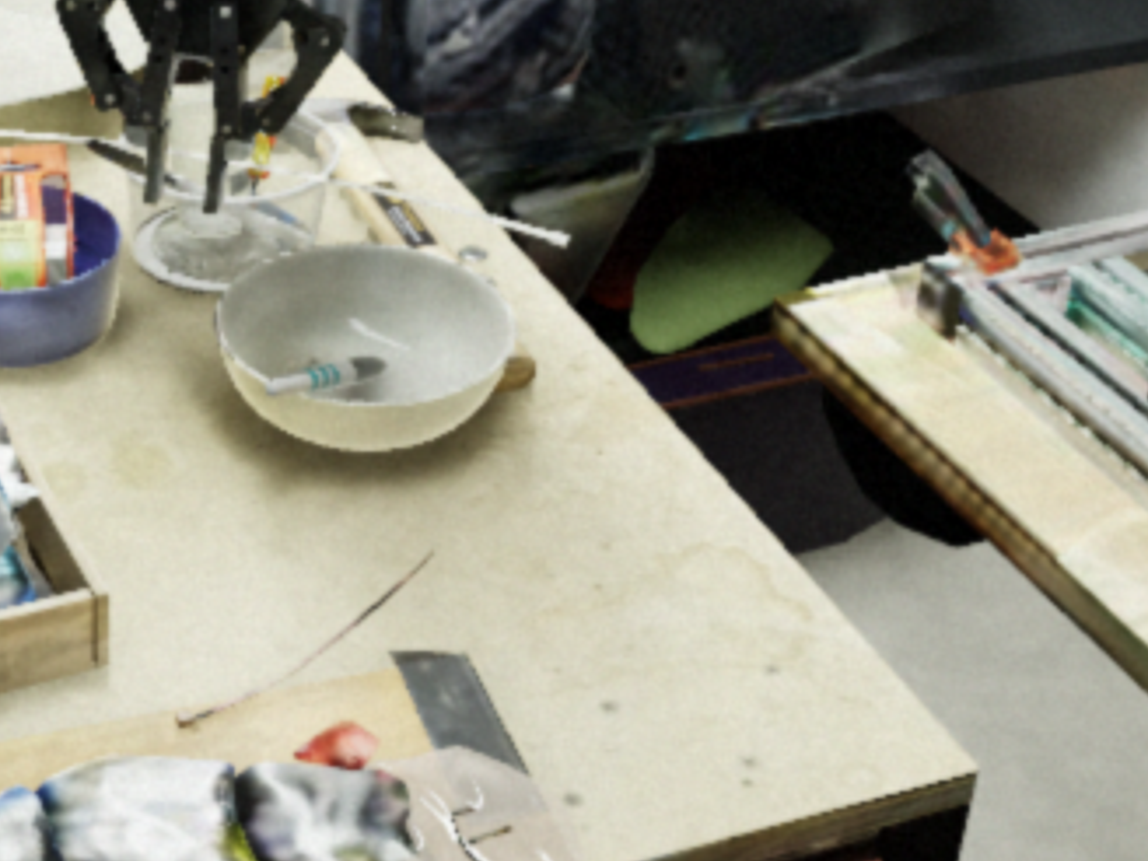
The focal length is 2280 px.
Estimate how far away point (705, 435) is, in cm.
219.6
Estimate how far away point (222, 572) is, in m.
0.993
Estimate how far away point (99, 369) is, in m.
1.132
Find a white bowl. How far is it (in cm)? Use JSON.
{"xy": [470, 348], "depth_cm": 111.0}
